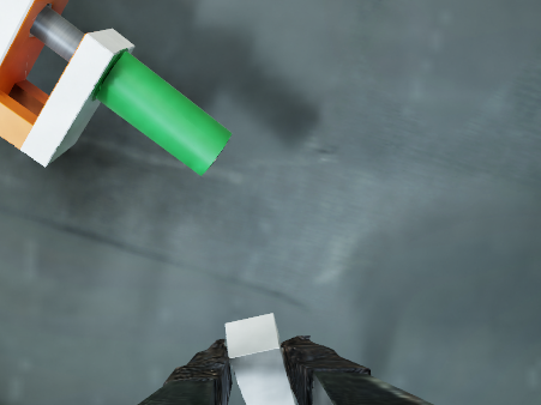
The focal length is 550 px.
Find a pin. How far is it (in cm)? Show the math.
Pixel: (170, 125)
Edges: (146, 136), (179, 92)
Span in pixels = √((179 - 146)² + (136 - 92)²) = 55 px
Physical span ≈ 1.4 cm
Distance from the camera = focal length × physical span / span in pixels = 550 × 1.4 / 55 = 14.0 cm
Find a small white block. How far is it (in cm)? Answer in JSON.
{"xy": [263, 350], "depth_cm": 13.2}
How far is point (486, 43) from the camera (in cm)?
17.3
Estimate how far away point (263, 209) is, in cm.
20.1
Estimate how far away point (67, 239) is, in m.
0.211
